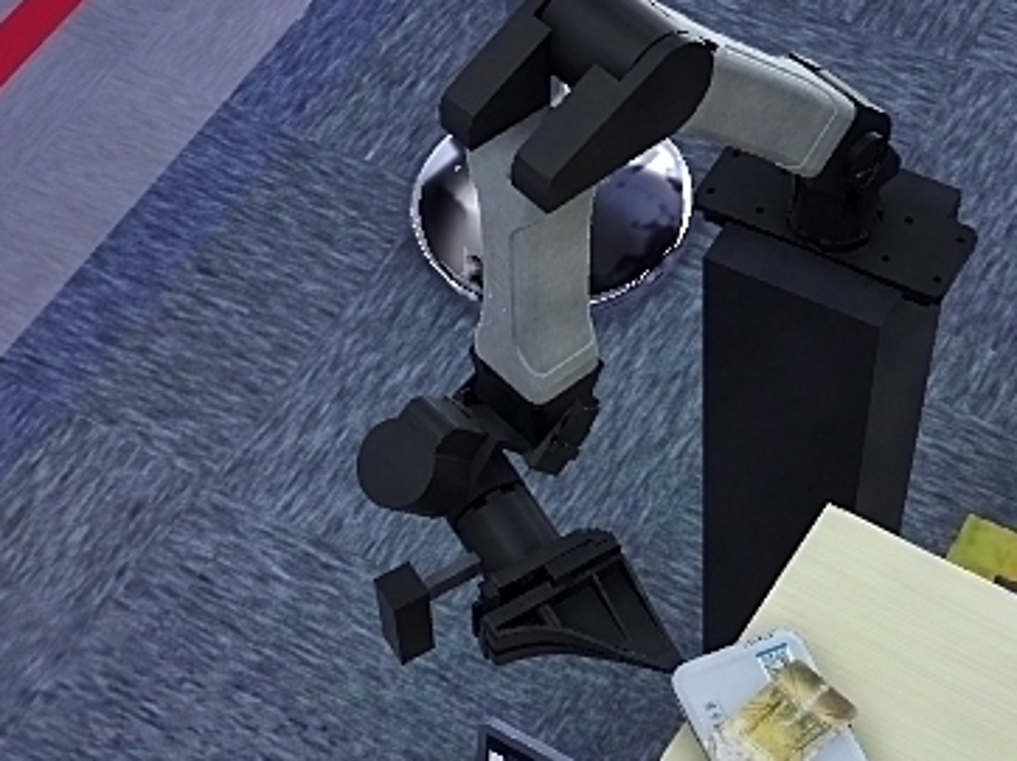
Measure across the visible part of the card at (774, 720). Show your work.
True span ≈ 5.4 cm
Opposite edges: (753, 697), (811, 760)
Apparent span = √((811 - 753)² + (760 - 697)²) = 86 px
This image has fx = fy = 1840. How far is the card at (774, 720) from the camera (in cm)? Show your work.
Depth = focal length × true span / apparent span = 1840 × 5.4 / 86 = 115.5 cm
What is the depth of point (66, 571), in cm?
210.6
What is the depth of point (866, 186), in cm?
122.9
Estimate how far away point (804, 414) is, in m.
1.425
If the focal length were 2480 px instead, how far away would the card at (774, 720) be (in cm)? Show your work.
Depth = focal length × true span / apparent span = 2480 × 5.4 / 86 = 155.7 cm
